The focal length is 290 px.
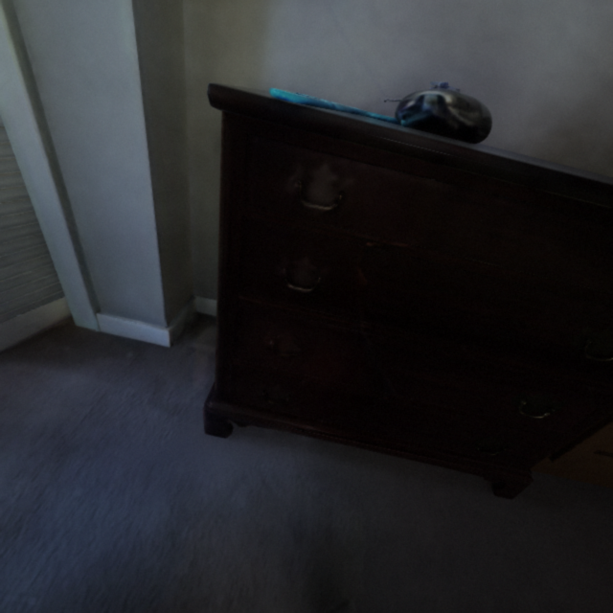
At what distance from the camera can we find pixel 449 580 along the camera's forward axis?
2.108 feet

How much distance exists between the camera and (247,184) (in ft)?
1.397

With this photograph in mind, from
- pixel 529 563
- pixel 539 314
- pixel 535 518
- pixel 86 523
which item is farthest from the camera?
pixel 535 518

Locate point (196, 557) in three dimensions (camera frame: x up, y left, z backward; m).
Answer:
(-0.514, 0.224, -0.589)

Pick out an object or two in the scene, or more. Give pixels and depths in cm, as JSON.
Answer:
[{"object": "dresser drawer", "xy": [446, 386], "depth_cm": 60.7}, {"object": "blue clothes hanger", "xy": [340, 107], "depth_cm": 43.8}]

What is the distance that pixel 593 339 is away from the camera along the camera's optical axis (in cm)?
49.9

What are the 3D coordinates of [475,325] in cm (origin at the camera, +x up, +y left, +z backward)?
(-3.3, -30.1, -51.3)

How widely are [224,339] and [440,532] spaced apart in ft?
2.338

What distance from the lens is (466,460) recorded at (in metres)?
0.752

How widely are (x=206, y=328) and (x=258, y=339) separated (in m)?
0.596

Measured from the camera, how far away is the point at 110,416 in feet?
2.553

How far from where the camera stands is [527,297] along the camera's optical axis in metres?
0.472

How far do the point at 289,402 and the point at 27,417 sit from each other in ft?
2.208

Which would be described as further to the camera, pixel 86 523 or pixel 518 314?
pixel 86 523

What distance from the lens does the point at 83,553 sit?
561mm

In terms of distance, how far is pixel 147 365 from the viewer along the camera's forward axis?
0.928 metres

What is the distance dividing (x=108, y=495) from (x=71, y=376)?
0.387 m

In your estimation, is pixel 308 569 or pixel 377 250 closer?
pixel 377 250
